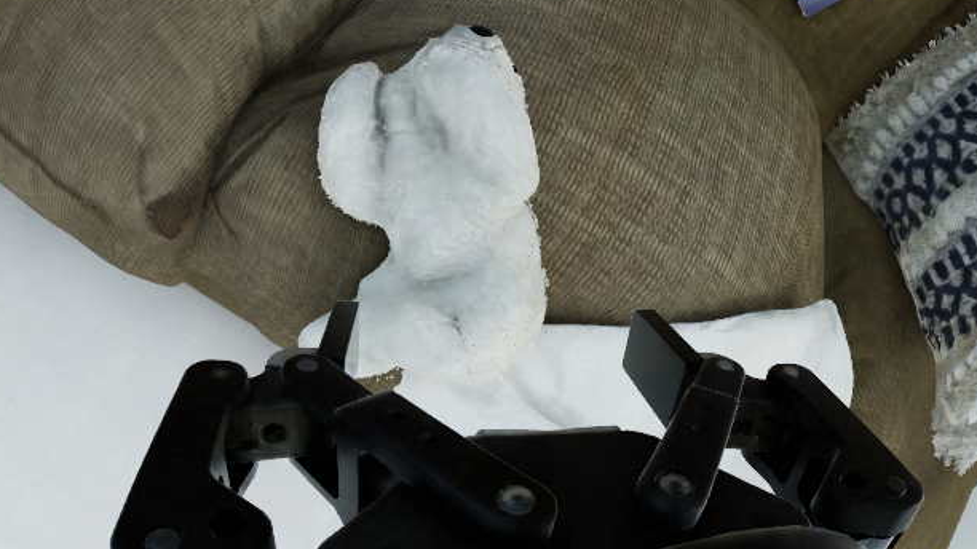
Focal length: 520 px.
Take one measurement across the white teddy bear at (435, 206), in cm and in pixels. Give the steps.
Physical size: about 15.0 cm
Opposite edges: (409, 60), (467, 384)
Size in the image = sqrt((467 - 409)^2 + (384 - 60)^2) = 329 px
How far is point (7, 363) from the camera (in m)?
0.35
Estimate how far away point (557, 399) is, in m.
0.30
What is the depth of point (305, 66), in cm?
32.4
